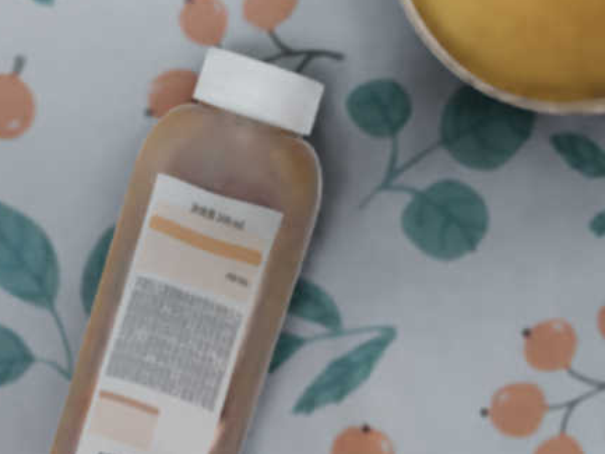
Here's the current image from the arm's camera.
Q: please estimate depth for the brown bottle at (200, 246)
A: Approximately 285 millimetres
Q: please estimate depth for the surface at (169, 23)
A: Approximately 317 millimetres
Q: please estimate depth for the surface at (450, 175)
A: Approximately 320 millimetres
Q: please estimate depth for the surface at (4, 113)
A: Approximately 322 millimetres
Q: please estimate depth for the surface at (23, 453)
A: Approximately 337 millimetres
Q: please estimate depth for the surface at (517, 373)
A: Approximately 328 millimetres
